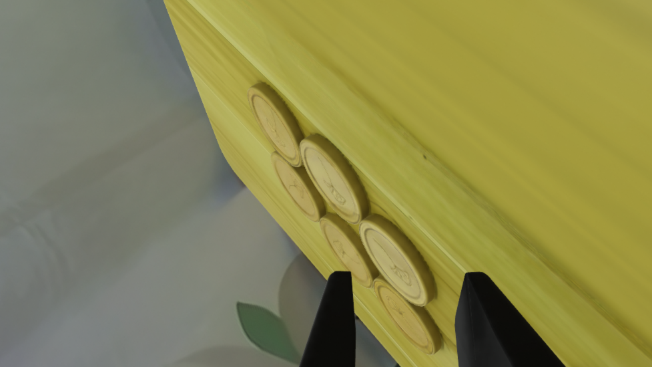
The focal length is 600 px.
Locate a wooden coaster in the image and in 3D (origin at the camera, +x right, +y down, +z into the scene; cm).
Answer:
(426, 331), at (8.0, 11.8, 47.8)

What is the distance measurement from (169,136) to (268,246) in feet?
0.666

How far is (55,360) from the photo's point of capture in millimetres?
719

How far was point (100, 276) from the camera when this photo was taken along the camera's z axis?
30.62 inches

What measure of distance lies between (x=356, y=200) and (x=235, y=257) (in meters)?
0.370

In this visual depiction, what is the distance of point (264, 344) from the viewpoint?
2.304ft

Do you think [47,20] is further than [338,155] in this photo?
Yes

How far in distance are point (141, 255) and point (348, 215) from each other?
41.5 cm

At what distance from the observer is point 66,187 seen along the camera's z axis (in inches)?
29.83

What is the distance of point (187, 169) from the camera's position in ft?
2.762

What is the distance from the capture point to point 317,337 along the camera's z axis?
0.079 meters

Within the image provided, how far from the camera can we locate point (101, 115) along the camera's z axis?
0.722 m

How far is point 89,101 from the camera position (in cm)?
70.0

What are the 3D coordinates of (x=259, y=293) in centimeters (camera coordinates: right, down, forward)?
(-8.3, 13.5, 74.0)

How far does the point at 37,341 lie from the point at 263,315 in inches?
11.10

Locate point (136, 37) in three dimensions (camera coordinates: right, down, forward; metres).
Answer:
(-0.217, -0.167, 0.686)

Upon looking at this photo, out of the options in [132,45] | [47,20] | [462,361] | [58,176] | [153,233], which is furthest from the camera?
[153,233]

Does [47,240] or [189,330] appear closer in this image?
[189,330]
